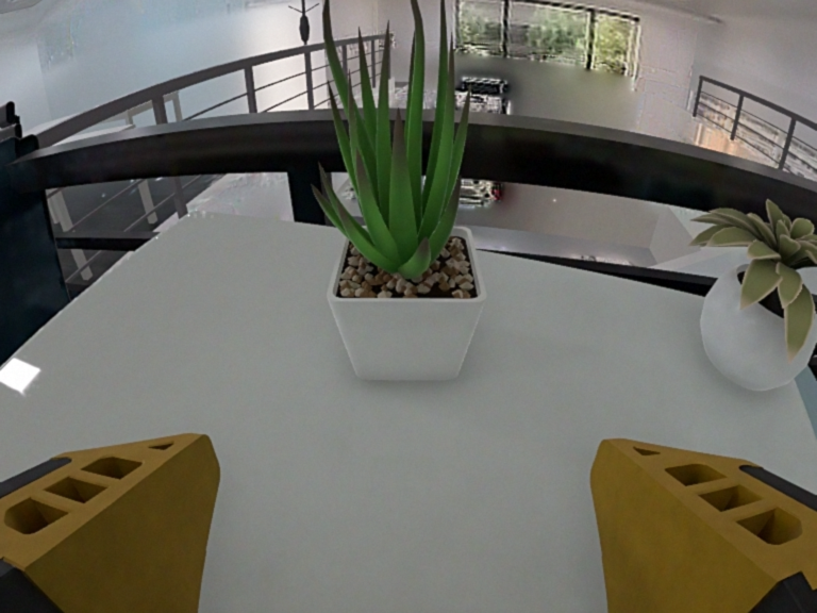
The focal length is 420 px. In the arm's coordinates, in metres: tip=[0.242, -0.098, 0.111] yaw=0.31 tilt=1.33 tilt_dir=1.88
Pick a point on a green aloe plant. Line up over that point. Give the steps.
Green aloe plant: pixel (389, 290)
Where the gripper would land: (405, 524)
Gap right in the image ≈ -0.006 m
Gap up in the image ≈ 0.063 m
Image right, in the arm's axes = (cos(yaw), sin(yaw)) = (cos(0.31), sin(0.31)) = (0.952, 0.305)
Image up, in the arm's axes = (-sin(yaw), cos(yaw)) = (-0.305, 0.952)
Move = gap right × image right + gap up × image up = -0.006 × (0.952, 0.305) + 0.063 × (-0.305, 0.952) = (-0.025, 0.058) m
Goal = tip + move = (0.242, -0.098) + (-0.025, 0.058) = (0.217, -0.040) m
Length of the move = √((-0.025)² + 0.058²) = 0.063 m
Lined up already (within 0.02 m)? 0.063 ≥ 0.02, so no
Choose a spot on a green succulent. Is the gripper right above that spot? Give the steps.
Green succulent: pixel (756, 330)
Where the gripper would land: (405, 524)
Gap right in the image ≈ 0.140 m
Gap up in the image ≈ 0.047 m
Image right, in the arm's axes = (cos(yaw), sin(yaw)) = (cos(0.31), sin(0.31)) = (0.952, 0.305)
Image up, in the arm's axes = (-sin(yaw), cos(yaw)) = (-0.305, 0.952)
Move = gap right × image right + gap up × image up = 0.140 × (0.952, 0.305) + 0.047 × (-0.305, 0.952) = (0.119, 0.087) m
Goal = tip + move = (0.242, -0.098) + (0.119, 0.087) = (0.361, -0.011) m
Length of the move = √(0.119² + 0.087²) = 0.147 m
Lined up (within 0.02 m)? 0.147 ≥ 0.02, so no
